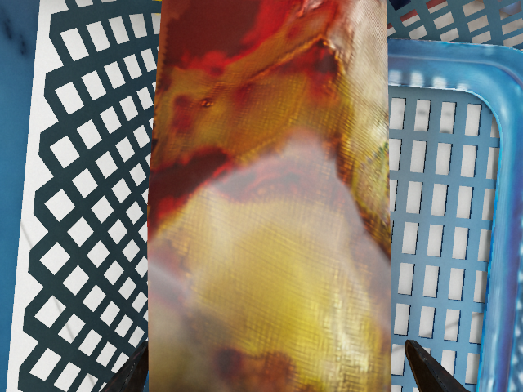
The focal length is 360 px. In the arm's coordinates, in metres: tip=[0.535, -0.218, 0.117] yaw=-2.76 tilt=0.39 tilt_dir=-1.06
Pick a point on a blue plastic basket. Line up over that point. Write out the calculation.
Blue plastic basket: at (443, 69)
Where the gripper would land: (279, 275)
Offset right in the picture ≈ 0.106 m
Offset up in the picture ≈ 0.135 m
Picture right, in the arm's axes = (cos(yaw), sin(yaw)) = (cos(-2.76), sin(-2.76)) = (-0.928, -0.372)
Picture up, in the arm's axes = (-sin(yaw), cos(yaw)) = (0.372, -0.928)
Move = offset right × picture right + offset up × picture up = 0.106 × (-0.928, -0.372) + 0.135 × (0.372, -0.928) = (-0.048, -0.165) m
Target = tip + move = (0.535, -0.218) + (-0.048, -0.165) = (0.487, -0.383) m
Distance to move = √((-0.048)² + (-0.165)²) = 0.172 m
Lined up already (within 0.02 m)? 0.172 ≥ 0.02, so no
